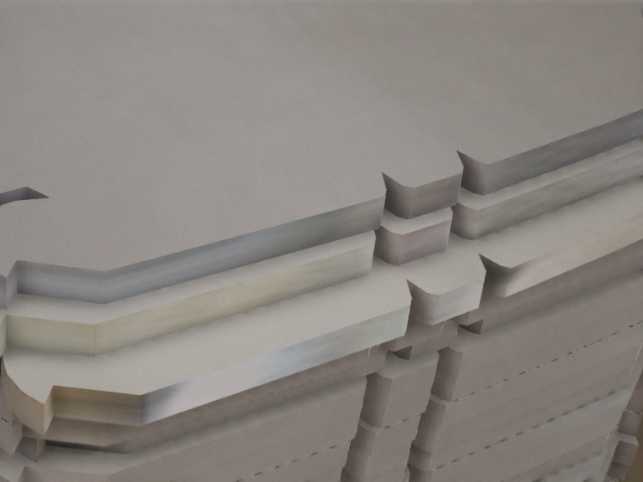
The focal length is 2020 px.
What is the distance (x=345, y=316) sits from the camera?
0.751 meters

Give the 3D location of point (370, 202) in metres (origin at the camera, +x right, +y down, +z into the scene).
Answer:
(0.018, -0.014, 0.756)

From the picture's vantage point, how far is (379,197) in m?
0.757

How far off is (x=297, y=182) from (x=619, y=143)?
0.146 metres

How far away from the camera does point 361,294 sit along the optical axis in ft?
2.501

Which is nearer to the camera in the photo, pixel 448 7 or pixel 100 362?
pixel 100 362

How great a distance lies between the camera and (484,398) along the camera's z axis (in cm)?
87.0

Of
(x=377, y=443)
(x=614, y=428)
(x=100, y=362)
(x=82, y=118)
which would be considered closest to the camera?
(x=100, y=362)

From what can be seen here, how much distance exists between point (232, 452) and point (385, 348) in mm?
74

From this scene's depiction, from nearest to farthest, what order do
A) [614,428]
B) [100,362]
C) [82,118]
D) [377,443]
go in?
[100,362] < [82,118] < [377,443] < [614,428]

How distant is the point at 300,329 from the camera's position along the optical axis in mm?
743

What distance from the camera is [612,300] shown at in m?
0.879

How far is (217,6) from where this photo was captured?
0.842m

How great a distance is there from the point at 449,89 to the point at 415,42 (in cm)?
3.3

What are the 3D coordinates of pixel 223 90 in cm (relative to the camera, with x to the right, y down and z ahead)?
(-3.9, -5.9, 79.7)

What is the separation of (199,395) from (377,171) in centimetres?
11.3

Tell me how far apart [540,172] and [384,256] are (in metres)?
0.075

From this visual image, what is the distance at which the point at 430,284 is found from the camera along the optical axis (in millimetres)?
771

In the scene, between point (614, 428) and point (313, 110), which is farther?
point (614, 428)

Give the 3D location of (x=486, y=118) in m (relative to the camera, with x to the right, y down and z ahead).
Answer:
(0.065, -0.049, 0.802)

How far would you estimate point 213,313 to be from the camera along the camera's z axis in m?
0.738

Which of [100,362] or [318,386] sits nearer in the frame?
[100,362]

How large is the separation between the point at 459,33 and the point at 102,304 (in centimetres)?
21.6
